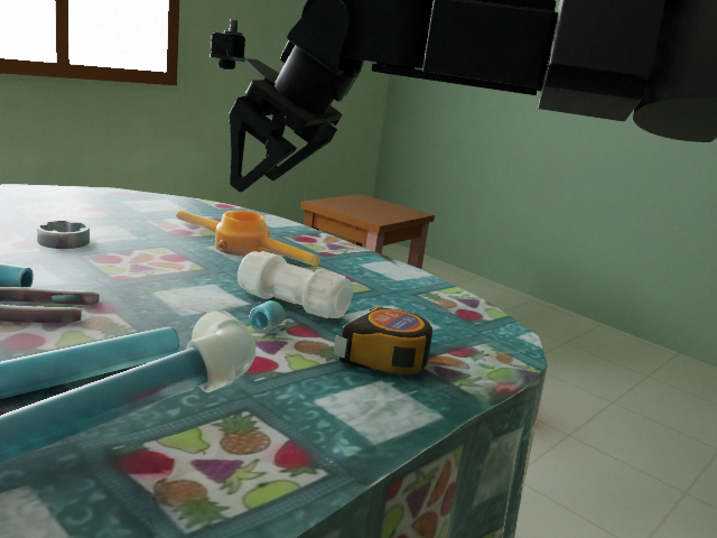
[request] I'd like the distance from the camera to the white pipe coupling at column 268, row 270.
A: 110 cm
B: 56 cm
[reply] B
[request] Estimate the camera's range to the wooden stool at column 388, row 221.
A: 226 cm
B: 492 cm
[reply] A
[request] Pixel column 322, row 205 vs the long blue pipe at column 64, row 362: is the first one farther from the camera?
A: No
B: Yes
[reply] B
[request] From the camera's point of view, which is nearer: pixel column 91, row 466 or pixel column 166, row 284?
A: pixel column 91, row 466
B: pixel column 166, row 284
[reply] A
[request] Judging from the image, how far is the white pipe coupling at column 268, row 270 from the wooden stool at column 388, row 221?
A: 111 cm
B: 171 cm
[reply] B
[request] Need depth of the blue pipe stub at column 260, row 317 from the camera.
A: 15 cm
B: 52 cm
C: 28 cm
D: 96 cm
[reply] B
